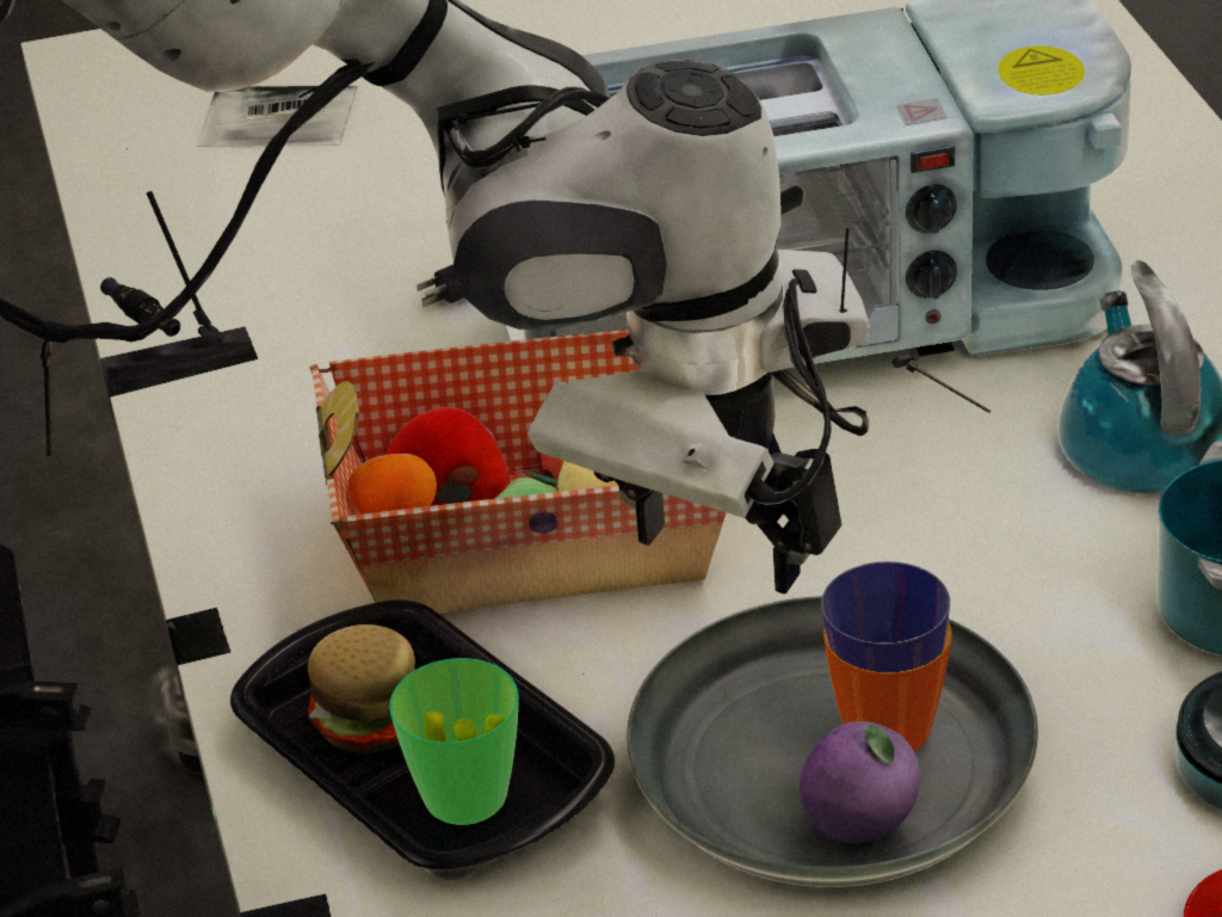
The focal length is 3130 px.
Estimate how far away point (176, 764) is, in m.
3.149
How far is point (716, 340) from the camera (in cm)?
169.9
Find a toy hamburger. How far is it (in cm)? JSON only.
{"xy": [365, 670], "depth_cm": 194.2}
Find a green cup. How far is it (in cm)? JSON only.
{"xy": [471, 781], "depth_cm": 188.1}
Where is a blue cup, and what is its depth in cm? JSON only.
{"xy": [912, 605], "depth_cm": 192.9}
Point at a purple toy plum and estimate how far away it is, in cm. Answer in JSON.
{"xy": [843, 768], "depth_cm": 182.8}
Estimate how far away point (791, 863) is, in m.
1.866
